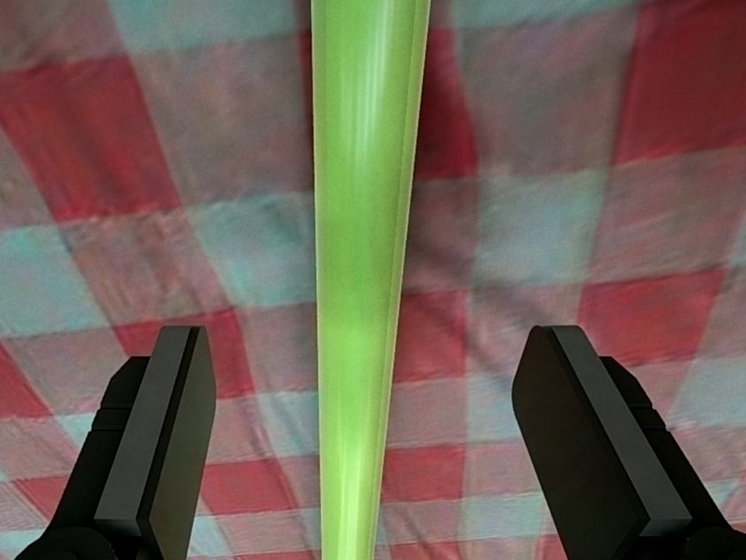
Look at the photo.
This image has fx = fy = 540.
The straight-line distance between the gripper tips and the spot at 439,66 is 5.7 centimetres.
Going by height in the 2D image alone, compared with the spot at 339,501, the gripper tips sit higher.
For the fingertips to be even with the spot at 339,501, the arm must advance 1.2 centimetres.
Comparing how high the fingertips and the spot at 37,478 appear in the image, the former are higher.
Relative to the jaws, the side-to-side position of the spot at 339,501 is 0.3 centimetres left.
